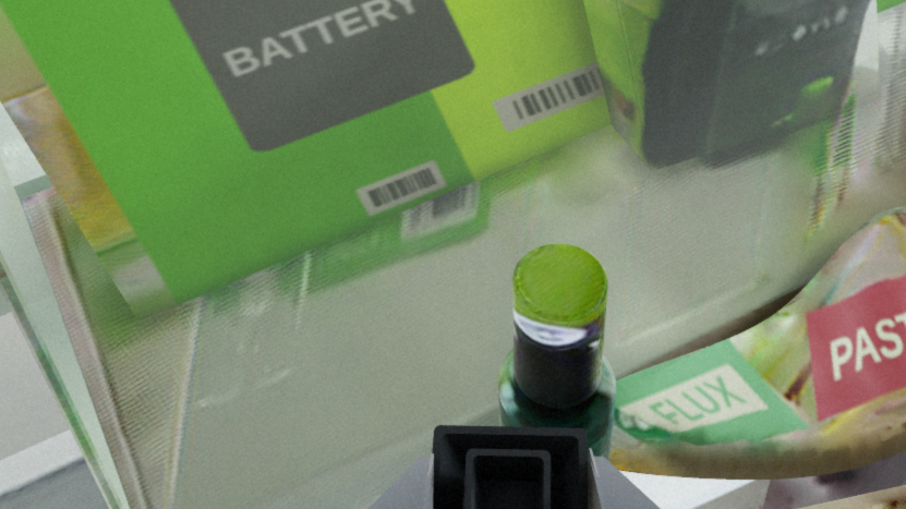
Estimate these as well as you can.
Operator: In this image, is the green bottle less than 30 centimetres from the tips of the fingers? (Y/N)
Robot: Y
